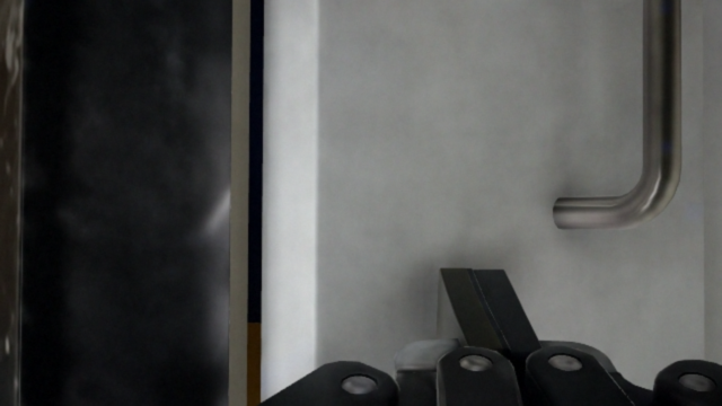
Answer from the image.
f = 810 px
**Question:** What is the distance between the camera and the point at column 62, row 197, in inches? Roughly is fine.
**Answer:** Roughly 5 in.

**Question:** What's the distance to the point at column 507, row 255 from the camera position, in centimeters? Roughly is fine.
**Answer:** 19 cm, roughly.

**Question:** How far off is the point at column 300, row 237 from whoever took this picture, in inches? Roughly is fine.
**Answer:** Depth: 6 in.

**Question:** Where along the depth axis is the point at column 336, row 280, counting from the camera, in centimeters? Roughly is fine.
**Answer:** Somewhere near 16 cm.

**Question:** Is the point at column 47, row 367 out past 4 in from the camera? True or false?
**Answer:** True

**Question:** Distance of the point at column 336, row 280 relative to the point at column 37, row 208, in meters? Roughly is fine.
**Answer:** Best guess: 0.06 m.

